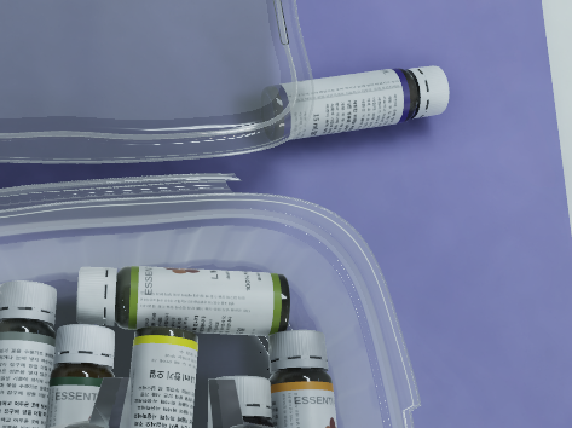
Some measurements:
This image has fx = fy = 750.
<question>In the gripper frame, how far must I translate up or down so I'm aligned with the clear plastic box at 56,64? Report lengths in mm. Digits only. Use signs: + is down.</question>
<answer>-102</answer>
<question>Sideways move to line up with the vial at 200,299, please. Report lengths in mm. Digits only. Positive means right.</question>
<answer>10</answer>
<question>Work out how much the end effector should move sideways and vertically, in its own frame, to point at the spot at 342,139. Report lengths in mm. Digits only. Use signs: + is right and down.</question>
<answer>(74, -73)</answer>
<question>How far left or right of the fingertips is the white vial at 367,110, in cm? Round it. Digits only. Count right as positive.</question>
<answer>8</answer>
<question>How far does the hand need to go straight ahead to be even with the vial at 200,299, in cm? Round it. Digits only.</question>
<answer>7</answer>
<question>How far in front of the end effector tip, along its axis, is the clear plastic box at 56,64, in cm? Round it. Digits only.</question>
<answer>10</answer>
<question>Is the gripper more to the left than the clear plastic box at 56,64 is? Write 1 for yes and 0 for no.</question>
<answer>0</answer>
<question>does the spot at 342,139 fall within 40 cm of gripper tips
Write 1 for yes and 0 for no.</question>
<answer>1</answer>
